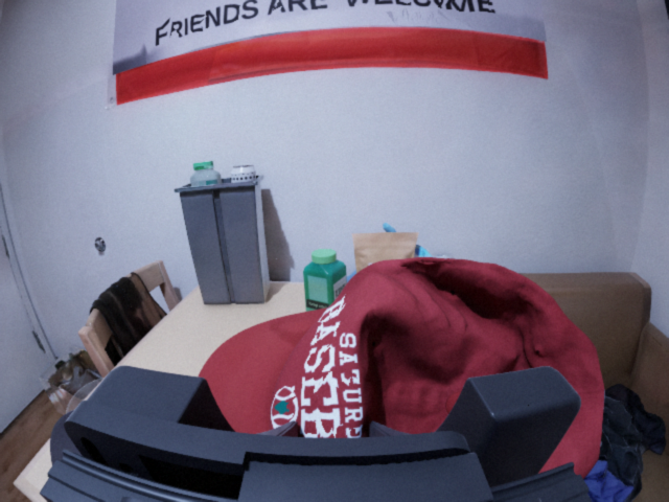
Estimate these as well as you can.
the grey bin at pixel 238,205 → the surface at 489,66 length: 82.1 centimetres
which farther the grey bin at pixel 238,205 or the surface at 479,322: the grey bin at pixel 238,205
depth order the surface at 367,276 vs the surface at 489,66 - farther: the surface at 489,66
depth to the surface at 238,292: 86.8 centimetres
